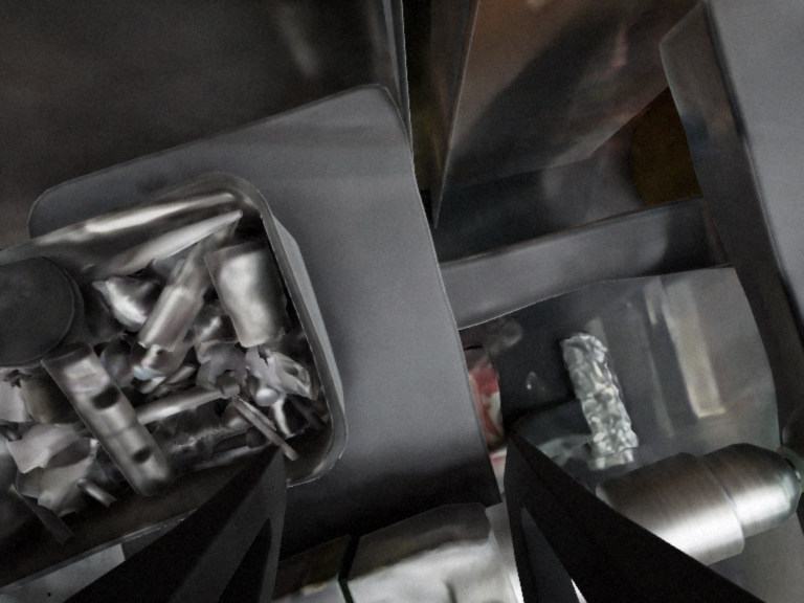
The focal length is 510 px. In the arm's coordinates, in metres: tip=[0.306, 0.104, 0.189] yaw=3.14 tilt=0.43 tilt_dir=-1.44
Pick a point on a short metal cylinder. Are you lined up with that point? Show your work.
Short metal cylinder: pixel (257, 291)
Going straight down, the gripper lands at: (409, 377)
Error right in the picture ≈ -0.052 m
Error up in the picture ≈ 0.039 m
Picture right, in the arm's axes = (cos(yaw), sin(yaw)) = (cos(3.14), sin(3.14)) = (-1.000, 0.002)
Picture up, in the arm's axes = (-sin(yaw), cos(yaw)) = (-0.002, -1.000)
Move = error right × picture right + error up × picture up = -0.052 × (-1.000, 0.002) + 0.039 × (-0.002, -1.000) = (0.052, -0.039) m
Goal = tip + move = (0.306, 0.104) + (0.052, -0.039) = (0.358, 0.065) m
Length of the move = √(0.052² + (-0.039)²) = 0.065 m
Lined up (within 0.02 m)? 0.065 ≥ 0.02, so no
